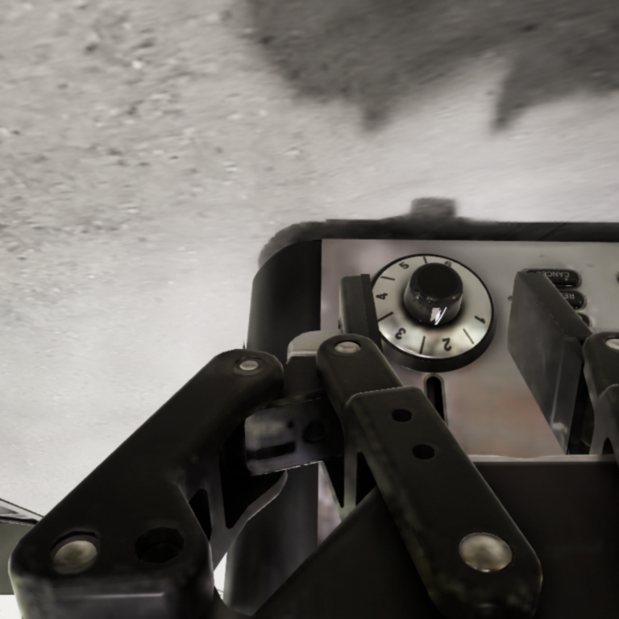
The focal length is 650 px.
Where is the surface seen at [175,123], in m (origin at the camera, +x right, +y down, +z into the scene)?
(-0.049, -0.068, 0.238)

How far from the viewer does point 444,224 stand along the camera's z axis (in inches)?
11.20

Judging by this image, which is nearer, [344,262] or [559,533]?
[559,533]

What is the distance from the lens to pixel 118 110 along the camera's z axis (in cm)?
23.3

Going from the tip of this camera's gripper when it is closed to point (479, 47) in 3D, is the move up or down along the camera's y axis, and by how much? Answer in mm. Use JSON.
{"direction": "up", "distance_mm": 83}

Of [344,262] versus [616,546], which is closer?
[616,546]

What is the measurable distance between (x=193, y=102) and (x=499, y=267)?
0.443 ft

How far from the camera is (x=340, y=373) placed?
0.374ft

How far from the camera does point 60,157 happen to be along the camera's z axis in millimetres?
254

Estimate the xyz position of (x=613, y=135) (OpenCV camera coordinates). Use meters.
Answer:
(0.111, -0.064, 0.239)

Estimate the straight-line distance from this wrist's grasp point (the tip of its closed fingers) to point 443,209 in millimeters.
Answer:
116

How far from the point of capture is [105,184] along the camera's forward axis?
0.877ft

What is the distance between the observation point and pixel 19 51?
8.39 inches

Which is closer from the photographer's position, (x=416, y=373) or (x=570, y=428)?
(x=570, y=428)

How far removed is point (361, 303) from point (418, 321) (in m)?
0.099

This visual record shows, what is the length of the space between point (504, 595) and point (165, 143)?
0.707ft

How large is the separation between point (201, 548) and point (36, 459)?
1.825ft

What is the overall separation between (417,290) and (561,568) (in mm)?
162

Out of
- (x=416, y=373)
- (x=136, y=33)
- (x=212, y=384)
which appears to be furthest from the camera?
(x=416, y=373)

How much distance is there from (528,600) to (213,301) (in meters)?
0.288

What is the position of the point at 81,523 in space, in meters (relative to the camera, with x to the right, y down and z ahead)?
(-0.029, 0.027, 0.082)

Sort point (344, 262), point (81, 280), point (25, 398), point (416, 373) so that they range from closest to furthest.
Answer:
point (416, 373) → point (344, 262) → point (81, 280) → point (25, 398)

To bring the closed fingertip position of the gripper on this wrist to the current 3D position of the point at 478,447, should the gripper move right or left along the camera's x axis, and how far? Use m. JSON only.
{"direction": "right", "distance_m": 0.025}

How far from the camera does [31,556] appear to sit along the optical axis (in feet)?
0.254

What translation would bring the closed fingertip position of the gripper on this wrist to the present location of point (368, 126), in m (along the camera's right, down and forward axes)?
(-0.012, -0.066, 0.068)

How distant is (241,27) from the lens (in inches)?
8.02

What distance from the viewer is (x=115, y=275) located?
32.4 centimetres
